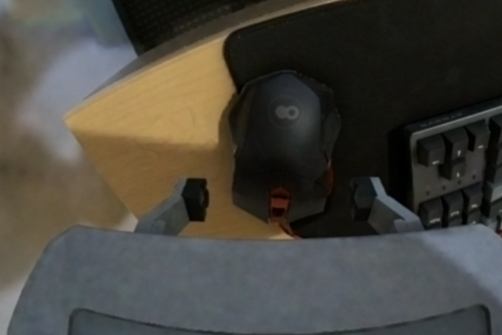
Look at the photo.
Query: Measured side to side, is the black mouse seen at [292, 145] larger than 100 millimeters? Reply YES or NO.
Result: NO
